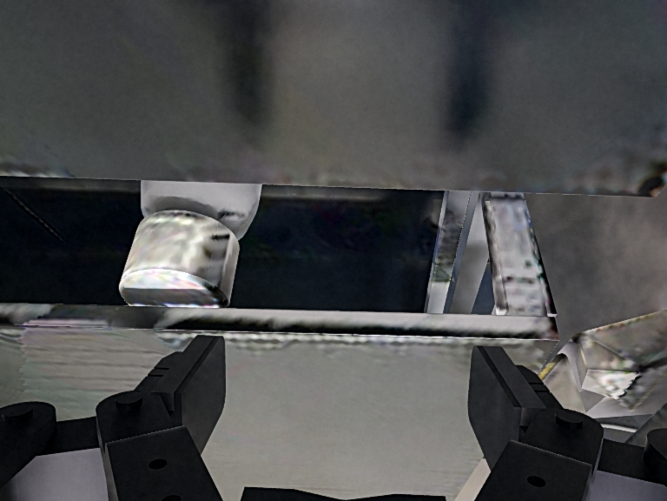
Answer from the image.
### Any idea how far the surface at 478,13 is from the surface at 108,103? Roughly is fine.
9 centimeters

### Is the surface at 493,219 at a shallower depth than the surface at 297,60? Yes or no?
no

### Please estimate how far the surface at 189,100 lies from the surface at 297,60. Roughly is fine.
3 centimeters

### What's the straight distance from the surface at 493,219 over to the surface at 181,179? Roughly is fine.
13 centimeters

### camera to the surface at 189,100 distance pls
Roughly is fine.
13 centimeters

